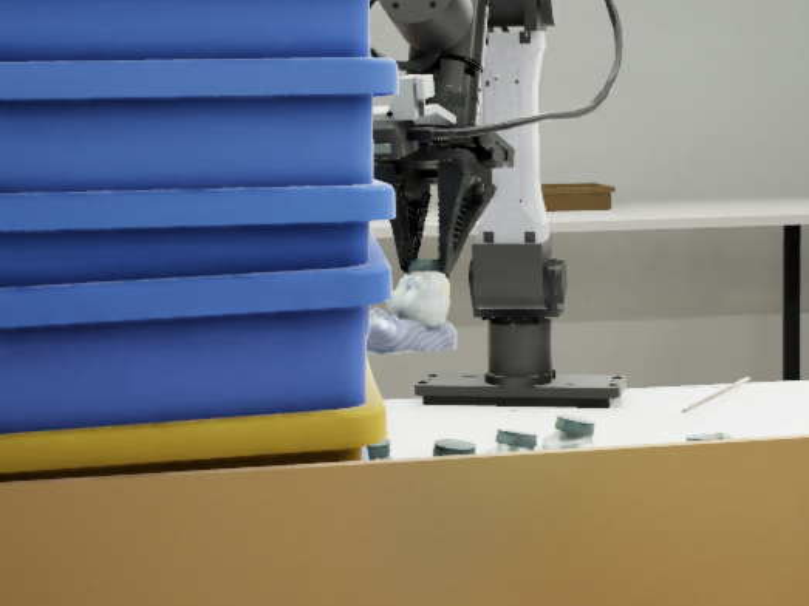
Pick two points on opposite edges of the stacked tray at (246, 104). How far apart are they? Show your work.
True span ≈ 5.1 cm
Edges: (198, 59), (200, 188)
Span in pixels = √((200 - 198)² + (188 - 59)²) = 129 px
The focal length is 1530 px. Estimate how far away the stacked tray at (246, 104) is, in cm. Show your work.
Depth = focal length × true span / span in pixels = 1530 × 5.1 / 129 = 60.5 cm
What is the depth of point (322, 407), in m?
0.619
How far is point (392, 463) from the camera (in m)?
0.592
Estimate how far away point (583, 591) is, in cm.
61.2
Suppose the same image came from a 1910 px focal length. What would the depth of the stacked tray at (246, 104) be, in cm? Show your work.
Depth = focal length × true span / span in pixels = 1910 × 5.1 / 129 = 75.5 cm
